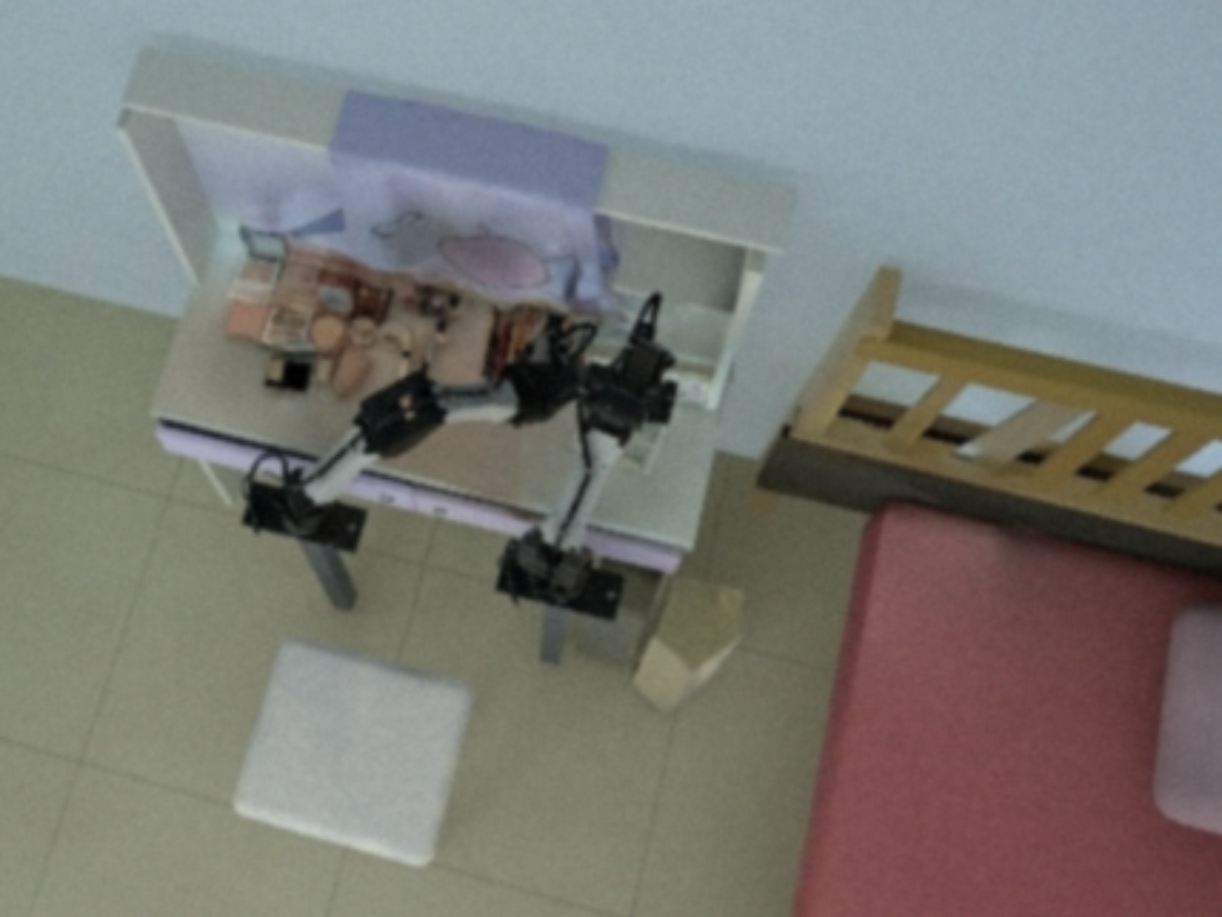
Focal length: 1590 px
What is the width of the stool at pixel <329, 772>? Roughly is fine.
Answer:
0.4 metres
Find which of the lavender curtain at pixel <432, 167> and the stool at pixel <329, 772> lies farther from the camera.
Answer:
the stool
